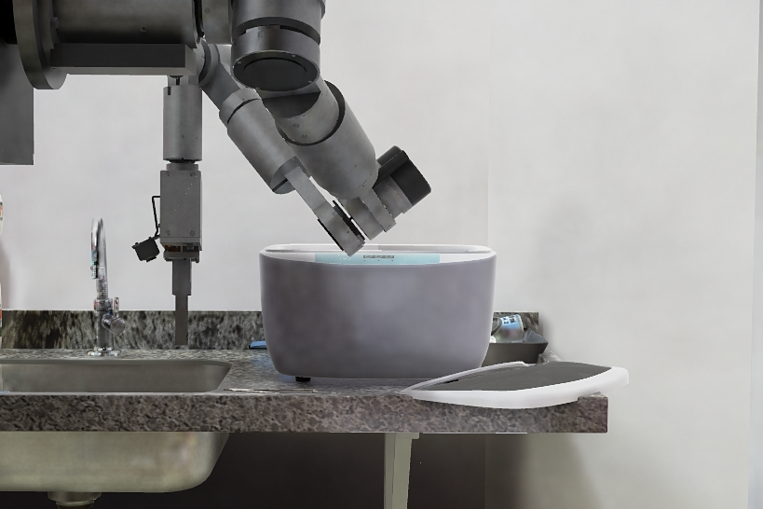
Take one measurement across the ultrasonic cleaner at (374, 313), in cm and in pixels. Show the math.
Physical size ≈ 27.6 cm
Endpoints: (262, 313), (493, 313)
Apparent size = 493 - 262 = 231 px
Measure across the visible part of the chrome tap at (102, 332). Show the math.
Physical size ≈ 8.0 cm
Endpoints: (100, 299), (104, 357)
Apparent size = √((104 - 100)² + (357 - 299)²) = 58 px
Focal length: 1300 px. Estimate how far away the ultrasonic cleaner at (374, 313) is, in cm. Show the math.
Depth = focal length × physical size / apparent size = 1300 × 27.6 / 231 = 155.3 cm
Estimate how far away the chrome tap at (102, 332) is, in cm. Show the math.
Depth = focal length × physical size / apparent size = 1300 × 8.0 / 58 = 179.3 cm
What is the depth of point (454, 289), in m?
1.516
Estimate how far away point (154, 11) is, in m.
1.051
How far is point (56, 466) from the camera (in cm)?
147.4
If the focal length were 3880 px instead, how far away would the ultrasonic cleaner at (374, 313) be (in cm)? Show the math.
Depth = focal length × physical size / apparent size = 3880 × 27.6 / 231 = 463.6 cm
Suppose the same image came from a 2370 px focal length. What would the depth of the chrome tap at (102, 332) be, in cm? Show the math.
Depth = focal length × physical size / apparent size = 2370 × 8.0 / 58 = 326.9 cm
